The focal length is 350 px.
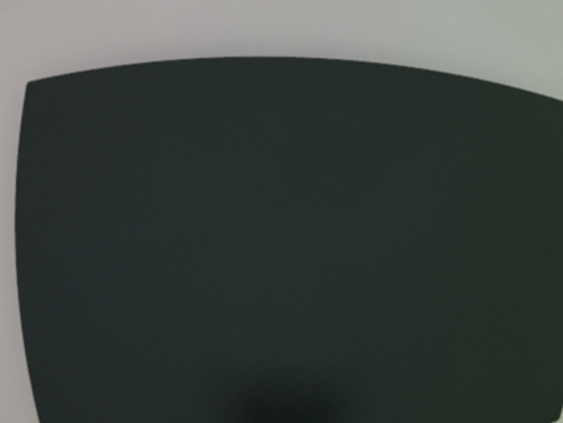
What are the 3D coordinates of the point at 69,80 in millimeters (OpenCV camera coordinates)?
(-50, -32, 69)

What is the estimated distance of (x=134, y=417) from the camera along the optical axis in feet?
0.218

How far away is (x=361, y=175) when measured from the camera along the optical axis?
7.2cm

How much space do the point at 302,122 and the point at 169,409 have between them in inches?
2.76

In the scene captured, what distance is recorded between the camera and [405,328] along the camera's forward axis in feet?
0.235

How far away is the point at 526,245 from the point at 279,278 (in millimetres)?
64

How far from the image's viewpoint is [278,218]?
2.78 inches

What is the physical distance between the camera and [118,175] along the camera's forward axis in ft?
0.226

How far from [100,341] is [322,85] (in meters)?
0.075

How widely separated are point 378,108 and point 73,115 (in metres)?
0.069

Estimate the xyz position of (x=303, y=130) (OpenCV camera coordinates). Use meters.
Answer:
(0.005, -0.017, 0.072)

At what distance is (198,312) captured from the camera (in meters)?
0.069

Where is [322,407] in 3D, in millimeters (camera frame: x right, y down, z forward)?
(10, 44, 70)

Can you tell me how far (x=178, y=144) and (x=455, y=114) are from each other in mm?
64

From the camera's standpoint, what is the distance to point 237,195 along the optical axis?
0.070 m

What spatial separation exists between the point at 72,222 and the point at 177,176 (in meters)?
0.027

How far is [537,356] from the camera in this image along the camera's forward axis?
2.91 inches

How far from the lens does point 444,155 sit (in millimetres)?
74
